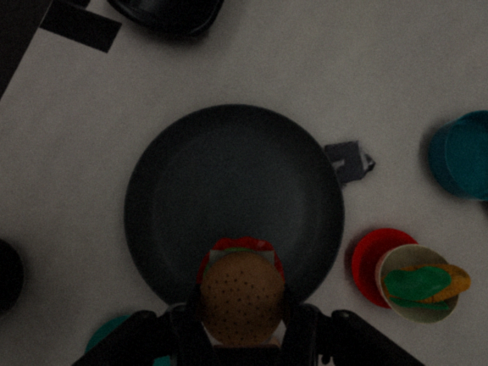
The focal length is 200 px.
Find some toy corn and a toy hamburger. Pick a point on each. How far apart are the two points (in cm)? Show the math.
Toy corn: at (405, 283), depth ≈ 21.6 cm
Toy hamburger: at (237, 295), depth ≈ 13.6 cm
Gap in the image plane ≈ 18.2 cm
Depth gap = 21.6 - 13.6 = 8.0 cm
Distance = sqrt(gap in the image plane^2 + depth gap^2) = sqrt(18.2^2 + 8.0^2) = 19.9 cm
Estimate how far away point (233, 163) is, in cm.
26.5
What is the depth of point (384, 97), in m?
0.287
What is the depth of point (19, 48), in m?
1.079
